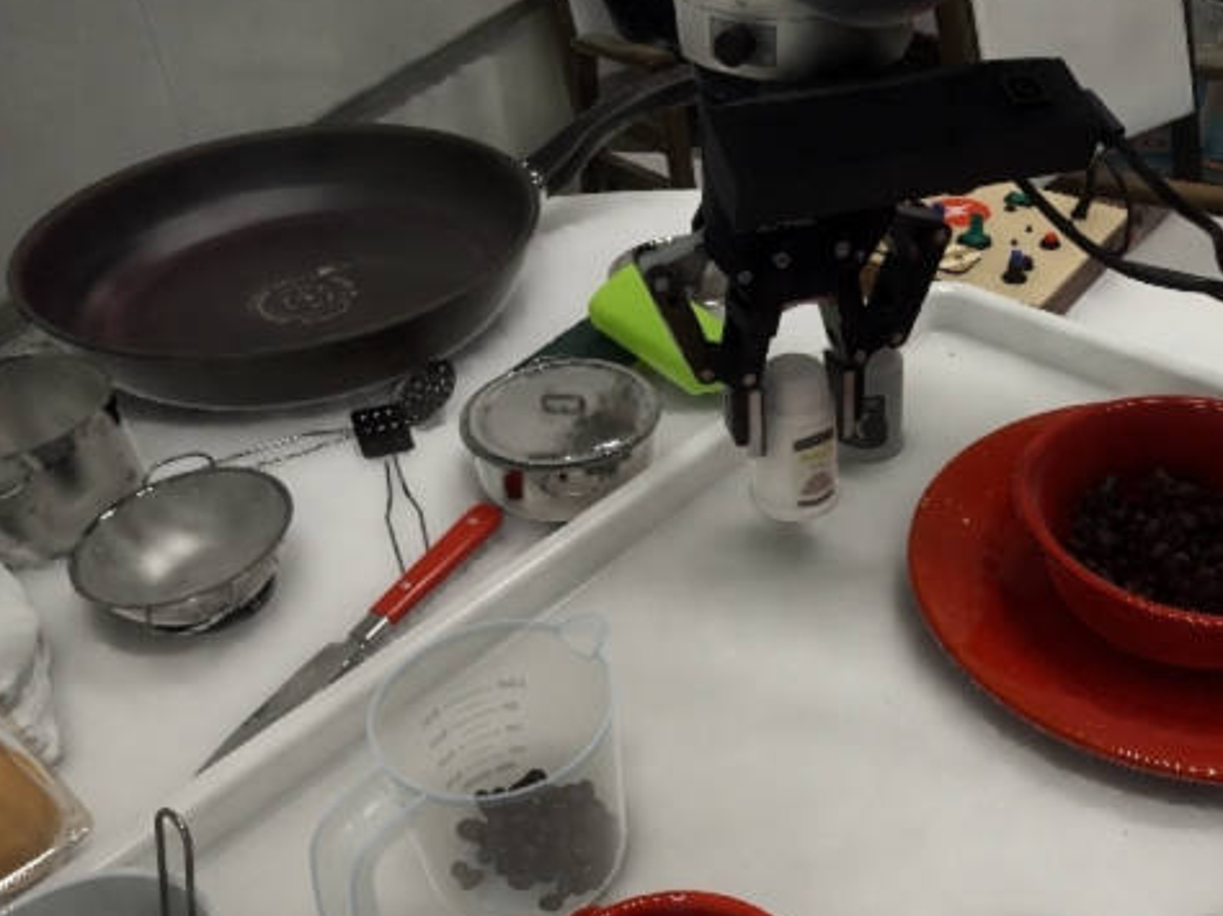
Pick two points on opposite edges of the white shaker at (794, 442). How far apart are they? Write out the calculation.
True size ≈ 7.8 cm
Endpoints: (794, 353), (794, 521)
Size in the image = 521 - 353 = 168 px
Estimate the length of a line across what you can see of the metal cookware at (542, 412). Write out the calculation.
True size ≈ 9.6 cm
Endpoints: (470, 412), (655, 412)
Size in the image = 655 - 470 = 185 px
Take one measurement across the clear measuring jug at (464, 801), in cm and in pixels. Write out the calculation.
True size ≈ 9.9 cm
Endpoints: (322, 816), (621, 785)
Size in the image = √((621 - 322)² + (816 - 785)²) = 301 px
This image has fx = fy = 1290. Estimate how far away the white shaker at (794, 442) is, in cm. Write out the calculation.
Distance = focal length × true size / size in the image = 1290 × 7.8 / 168 = 59.9 cm
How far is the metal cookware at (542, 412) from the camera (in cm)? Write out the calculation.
Distance = focal length × true size / size in the image = 1290 × 9.6 / 185 = 66.9 cm
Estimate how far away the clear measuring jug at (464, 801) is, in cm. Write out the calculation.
Distance = focal length × true size / size in the image = 1290 × 9.9 / 301 = 42.4 cm
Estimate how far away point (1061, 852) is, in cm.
48.8
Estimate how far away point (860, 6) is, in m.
0.331
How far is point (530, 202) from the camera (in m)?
0.825
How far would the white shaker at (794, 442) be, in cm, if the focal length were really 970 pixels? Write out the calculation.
Distance = focal length × true size / size in the image = 970 × 7.8 / 168 = 45.0 cm
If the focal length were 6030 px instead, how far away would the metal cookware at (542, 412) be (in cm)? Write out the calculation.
Distance = focal length × true size / size in the image = 6030 × 9.6 / 185 = 312.9 cm
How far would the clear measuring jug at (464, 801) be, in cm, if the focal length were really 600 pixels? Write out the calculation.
Distance = focal length × true size / size in the image = 600 × 9.9 / 301 = 19.7 cm
